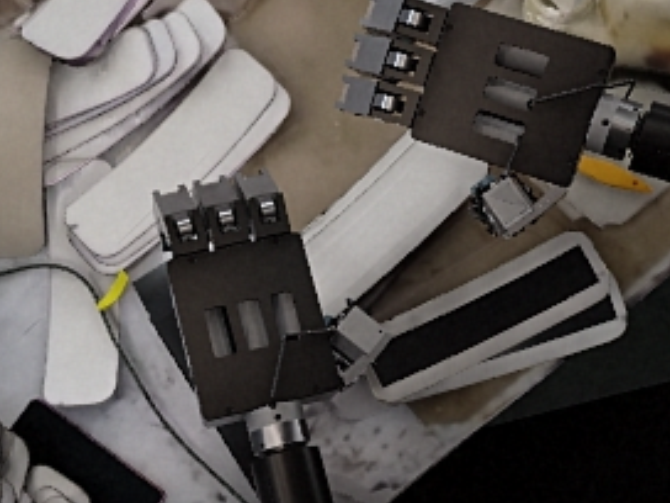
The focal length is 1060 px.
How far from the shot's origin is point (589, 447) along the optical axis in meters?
1.284

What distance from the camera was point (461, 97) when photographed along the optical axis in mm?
773

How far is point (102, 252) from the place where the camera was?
3.398 ft

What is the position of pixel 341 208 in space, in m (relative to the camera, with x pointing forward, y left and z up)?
(0.995, -0.006, 0.039)

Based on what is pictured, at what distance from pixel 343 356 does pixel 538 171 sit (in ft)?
0.645

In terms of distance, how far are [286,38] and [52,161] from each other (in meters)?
0.266

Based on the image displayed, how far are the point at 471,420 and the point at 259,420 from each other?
306mm

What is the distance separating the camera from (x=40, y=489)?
0.978 meters

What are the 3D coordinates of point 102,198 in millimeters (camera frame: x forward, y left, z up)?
(1060, 230, 51)

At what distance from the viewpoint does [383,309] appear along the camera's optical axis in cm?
101.5

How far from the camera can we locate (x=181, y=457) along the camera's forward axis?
1004 mm

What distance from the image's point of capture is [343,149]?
1058 millimetres

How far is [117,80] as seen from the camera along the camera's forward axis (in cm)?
108.6
